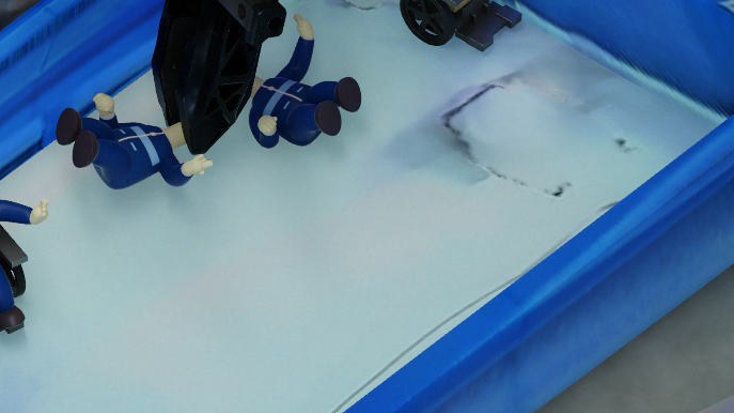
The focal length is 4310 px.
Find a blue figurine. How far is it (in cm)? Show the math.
Location: (114, 153)
Endpoints: (57, 122), (195, 174)
Size in the image = √((195 − 57)² + (174 − 122)²) = 147 px
Physical size ≈ 5.5 cm
Distance = focal length × physical size ÷ size in the image = 4310 × 5.5 ÷ 147 = 161.3 cm
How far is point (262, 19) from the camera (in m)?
1.540
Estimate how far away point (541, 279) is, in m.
1.535
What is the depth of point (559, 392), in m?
1.572
